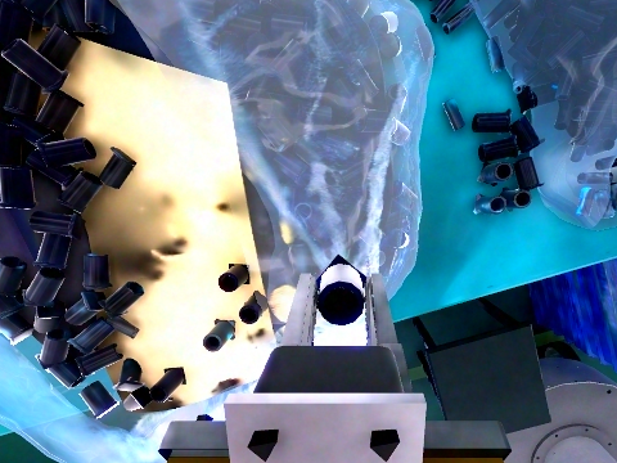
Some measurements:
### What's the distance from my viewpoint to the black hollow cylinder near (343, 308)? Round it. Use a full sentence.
The camera is separated from the black hollow cylinder near (343, 308) by 13 cm.

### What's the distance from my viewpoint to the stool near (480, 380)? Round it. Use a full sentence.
The camera is separated from the stool near (480, 380) by 67 cm.

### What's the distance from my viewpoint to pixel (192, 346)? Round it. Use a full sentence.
The camera is separated from pixel (192, 346) by 35 cm.

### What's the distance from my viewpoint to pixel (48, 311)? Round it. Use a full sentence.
The camera is separated from pixel (48, 311) by 33 cm.

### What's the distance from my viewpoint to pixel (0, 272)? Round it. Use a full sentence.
The camera is separated from pixel (0, 272) by 32 cm.

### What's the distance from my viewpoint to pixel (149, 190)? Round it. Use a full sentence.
The camera is separated from pixel (149, 190) by 33 cm.

